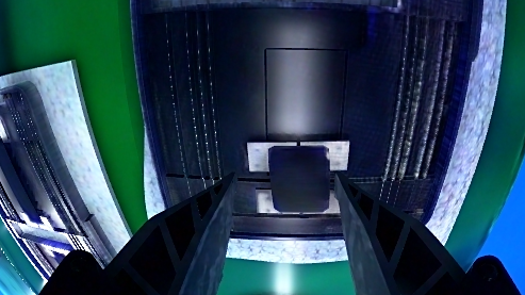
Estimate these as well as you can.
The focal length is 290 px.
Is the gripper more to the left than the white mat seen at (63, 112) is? No
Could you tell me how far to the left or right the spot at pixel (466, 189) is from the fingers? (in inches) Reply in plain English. The left/right displacement of the spot at pixel (466, 189) relative to the tool tip is 4.6 inches right.
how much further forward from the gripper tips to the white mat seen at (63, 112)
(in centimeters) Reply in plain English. Ignoring sideways offset, the white mat seen at (63, 112) is ahead of the fingertips along the approach axis by 4.3 centimeters.
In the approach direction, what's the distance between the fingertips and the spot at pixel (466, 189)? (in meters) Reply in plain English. Along where the gripper points, the separation between its tips and the spot at pixel (466, 189) is 0.037 meters.
